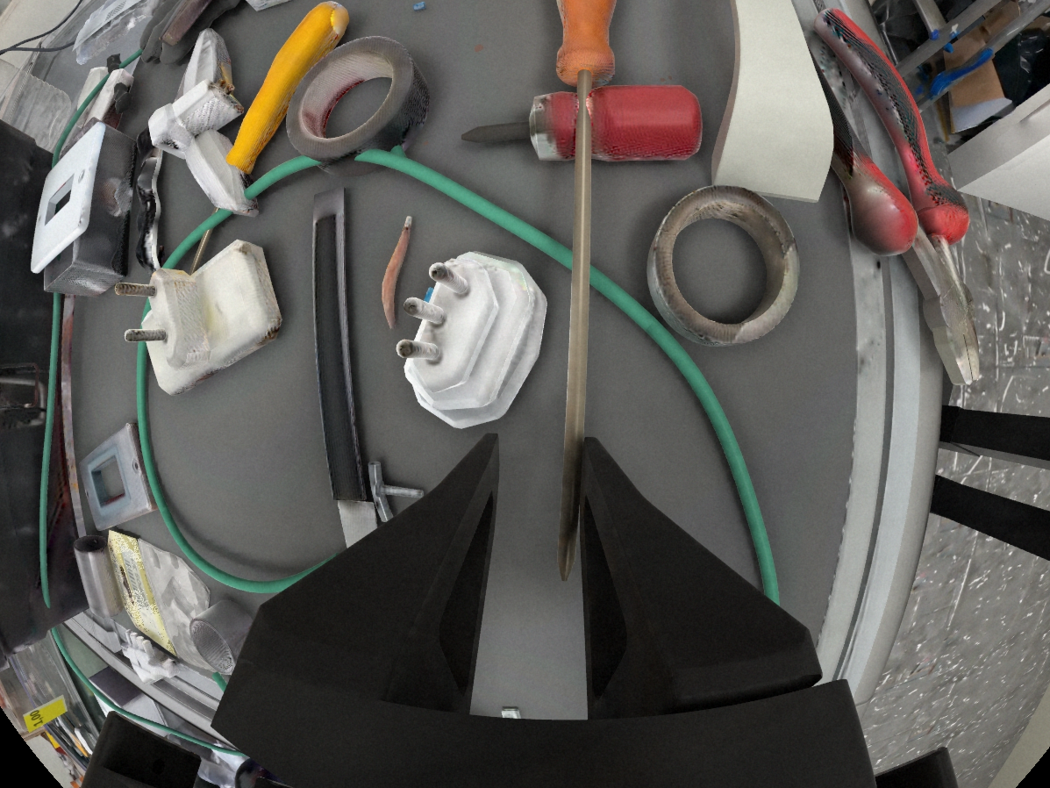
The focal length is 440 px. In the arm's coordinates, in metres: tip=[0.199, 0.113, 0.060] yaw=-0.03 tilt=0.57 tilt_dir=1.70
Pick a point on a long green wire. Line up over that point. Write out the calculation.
Long green wire: pixel (55, 296)
Going straight down, the gripper lands at: (550, 434)
Gap right in the picture ≈ -0.288 m
Gap up in the picture ≈ 0.047 m
Picture right, in the arm's axes = (cos(yaw), sin(yaw)) = (cos(-0.03), sin(-0.03)) = (1.000, -0.030)
Picture up, in the arm's axes = (-sin(yaw), cos(yaw)) = (0.030, 1.000)
Move = gap right × picture right + gap up × picture up = -0.288 × (1.000, -0.030) + 0.047 × (0.030, 1.000) = (-0.287, 0.056) m
New position = tip + move = (0.199, 0.113) + (-0.287, 0.056) = (-0.088, 0.169) m
Length of the move = √((-0.287)² + 0.056²) = 0.292 m
Lined up before moving (within 0.02 m)? 0.292 ≥ 0.02, so no
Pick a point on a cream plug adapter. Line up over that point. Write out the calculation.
Cream plug adapter: pixel (231, 285)
Going straight down, the gripper lands at: (550, 434)
Gap right in the picture ≈ -0.122 m
Gap up in the picture ≈ 0.047 m
Picture right, in the arm's axes = (cos(yaw), sin(yaw)) = (cos(-0.03), sin(-0.03)) = (1.000, -0.030)
Picture up, in the arm's axes = (-sin(yaw), cos(yaw)) = (0.030, 1.000)
Move = gap right × picture right + gap up × picture up = -0.122 × (1.000, -0.030) + 0.047 × (0.030, 1.000) = (-0.121, 0.051) m
New position = tip + move = (0.199, 0.113) + (-0.121, 0.051) = (0.078, 0.164) m
Length of the move = √((-0.121)² + 0.051²) = 0.131 m
Lined up before moving (within 0.02 m)? 0.131 ≥ 0.02, so no
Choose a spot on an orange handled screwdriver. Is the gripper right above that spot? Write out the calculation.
Orange handled screwdriver: pixel (587, 40)
Going straight down, the gripper lands at: (550, 434)
Gap right in the picture ≈ 0.009 m
Gap up in the picture ≈ 0.129 m
Picture right, in the arm's axes = (cos(yaw), sin(yaw)) = (cos(-0.03), sin(-0.03)) = (1.000, -0.030)
Picture up, in the arm's axes = (-sin(yaw), cos(yaw)) = (0.030, 1.000)
Move = gap right × picture right + gap up × picture up = 0.009 × (1.000, -0.030) + 0.129 × (0.030, 1.000) = (0.013, 0.129) m
New position = tip + move = (0.199, 0.113) + (0.013, 0.129) = (0.212, 0.242) m
Length of the move = √(0.013² + 0.129²) = 0.130 m
Lined up (within 0.02 m)? 0.130 ≥ 0.02, so no
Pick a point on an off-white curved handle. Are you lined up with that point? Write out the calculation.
Off-white curved handle: pixel (766, 116)
Going straight down, the gripper lands at: (550, 434)
Gap right in the picture ≈ 0.067 m
Gap up in the picture ≈ 0.105 m
Picture right, in the arm's axes = (cos(yaw), sin(yaw)) = (cos(-0.03), sin(-0.03)) = (1.000, -0.030)
Picture up, in the arm's axes = (-sin(yaw), cos(yaw)) = (0.030, 1.000)
Move = gap right × picture right + gap up × picture up = 0.067 × (1.000, -0.030) + 0.105 × (0.030, 1.000) = (0.070, 0.103) m
New position = tip + move = (0.199, 0.113) + (0.070, 0.103) = (0.269, 0.216) m
Length of the move = √(0.070² + 0.103²) = 0.125 m
Lined up (within 0.02 m)? 0.125 ≥ 0.02, so no
